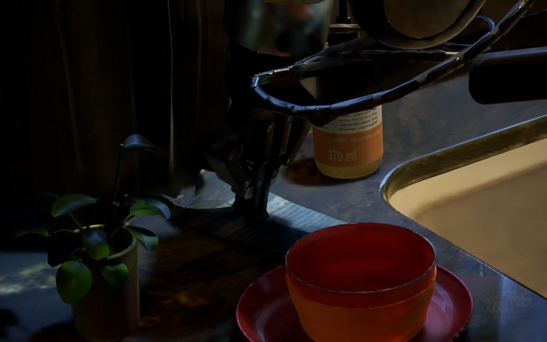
1. In terms of depth, which comes first from the camera: the spot at [426, 292] or the spot at [330, 225]?
The spot at [426, 292]
2. Estimate depth: the bowl at pixel [370, 264].
4.5 ft
3. Determine whether the spot at [290, 30] is located at a distance greater than 2.2 ft from the camera.
Yep
4. Estimate the camera's range to the plant at pixel [93, 265].
4.3 ft
5. Estimate depth: the spot at [424, 334].
4.3 ft
